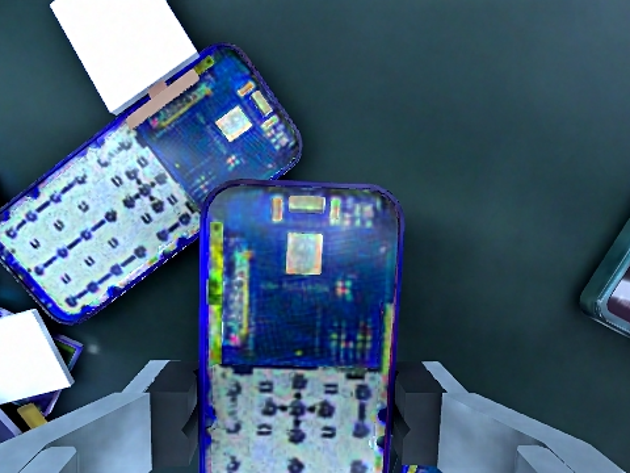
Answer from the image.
The camera is separated from the spot at pixel [129, 404] by 62 millimetres.
In camera coordinates, the spot at pixel [484, 304] has a depth of 134 millimetres.
Ranking the spot at pixel [4, 446] and the loose screen @ [19, 350] by depth, the farther comes out as the loose screen @ [19, 350].
From the viewpoint of this photo, the spot at pixel [508, 210] is 130 millimetres away.
The distance from the camera to the phone circuit board @ [298, 250] comes out to 74 millimetres.
